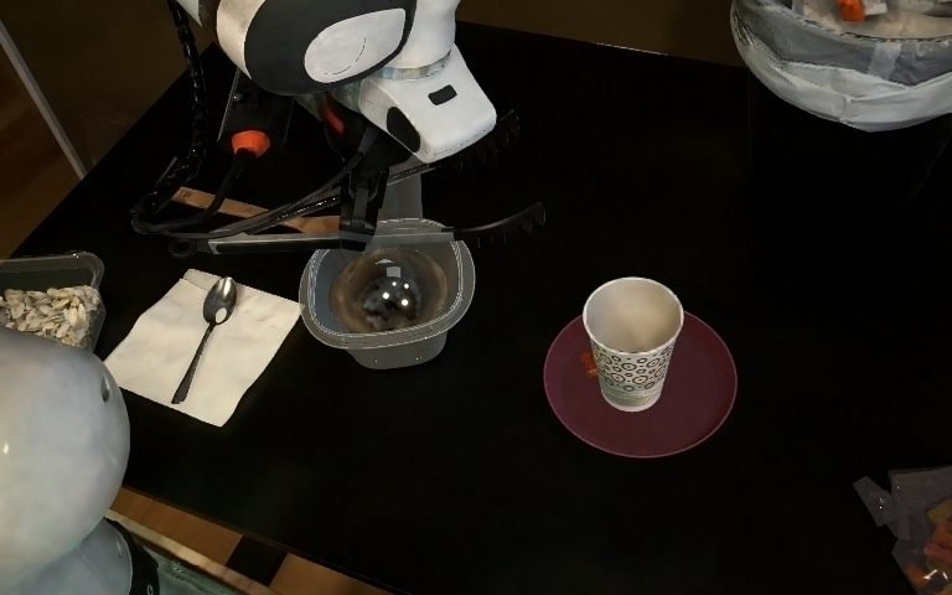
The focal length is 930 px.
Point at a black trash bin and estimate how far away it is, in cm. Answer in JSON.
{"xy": [821, 84], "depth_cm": 84.1}
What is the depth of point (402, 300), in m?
1.007
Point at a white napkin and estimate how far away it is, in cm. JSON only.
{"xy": [259, 329], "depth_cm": 101.2}
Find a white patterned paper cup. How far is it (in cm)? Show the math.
Pixel: (624, 343)
Endpoints: (593, 354), (680, 331)
Apparent size = sqrt((680 - 593)^2 + (354 - 331)^2) = 90 px
Real size ≈ 8.2 cm
Distance from the camera = focal length * real size / apparent size = 930 * 8.2 / 90 = 84.7 cm
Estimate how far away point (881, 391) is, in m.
0.891
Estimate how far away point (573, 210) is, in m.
1.085
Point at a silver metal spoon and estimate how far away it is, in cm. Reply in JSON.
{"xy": [218, 295], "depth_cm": 104.0}
